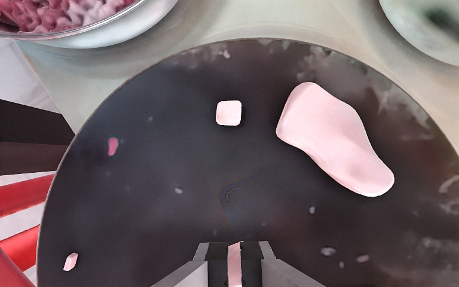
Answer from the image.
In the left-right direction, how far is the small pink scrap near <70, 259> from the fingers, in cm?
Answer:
left 10.8 centimeters
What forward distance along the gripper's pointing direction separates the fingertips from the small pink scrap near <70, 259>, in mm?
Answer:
20 millimeters
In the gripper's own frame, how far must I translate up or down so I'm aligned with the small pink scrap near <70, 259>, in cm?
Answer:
down 1.5 centimeters
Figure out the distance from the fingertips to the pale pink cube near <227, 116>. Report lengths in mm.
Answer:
79 millimeters
